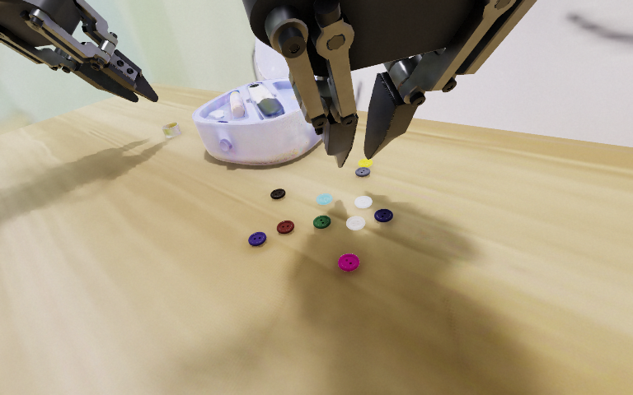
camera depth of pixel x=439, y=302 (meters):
0.137
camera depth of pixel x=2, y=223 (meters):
0.265
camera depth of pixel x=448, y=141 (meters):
0.250
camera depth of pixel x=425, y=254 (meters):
0.160
